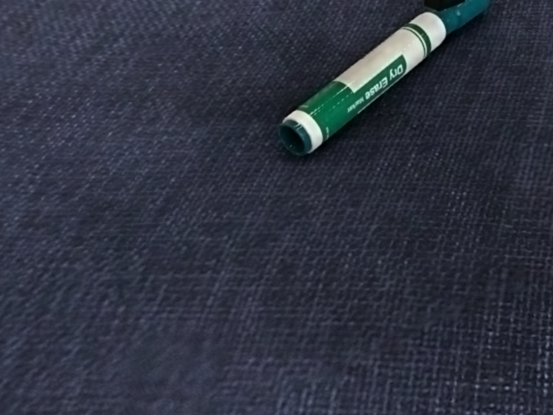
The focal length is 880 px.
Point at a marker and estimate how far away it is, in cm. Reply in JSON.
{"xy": [384, 72], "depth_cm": 37.8}
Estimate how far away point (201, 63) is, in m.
0.415
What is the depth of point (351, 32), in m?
0.425
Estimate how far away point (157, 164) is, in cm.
36.5
